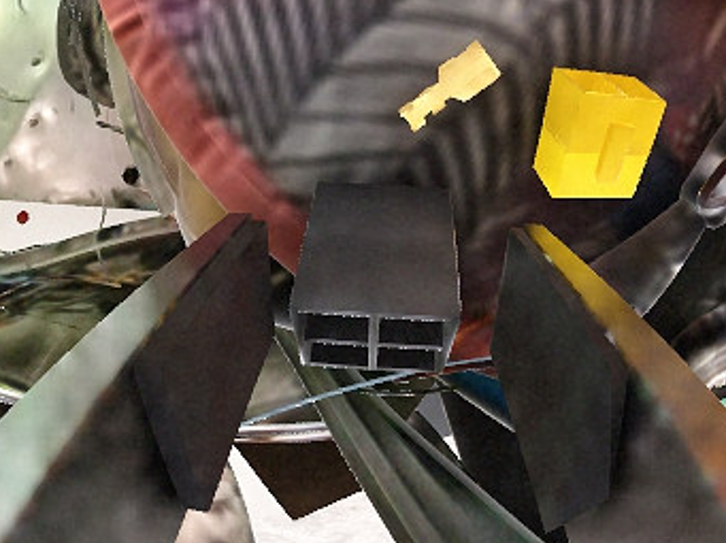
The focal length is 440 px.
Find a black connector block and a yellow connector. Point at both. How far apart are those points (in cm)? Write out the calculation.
Black connector block: pixel (386, 277), depth ≈ 7.5 cm
Yellow connector: pixel (601, 128), depth ≈ 6.7 cm
Offset across the image ≈ 4.6 cm
Depth offset = 7.5 − 6.7 = 0.8 cm
Straight-line distance = √(offset across the image² + depth offset²) = √(4.6² + 0.8²) = 4.7 cm
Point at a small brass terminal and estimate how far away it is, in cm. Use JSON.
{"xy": [465, 79], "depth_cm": 7.3}
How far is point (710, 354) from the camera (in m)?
0.108
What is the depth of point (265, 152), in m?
0.090
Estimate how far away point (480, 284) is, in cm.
11.6
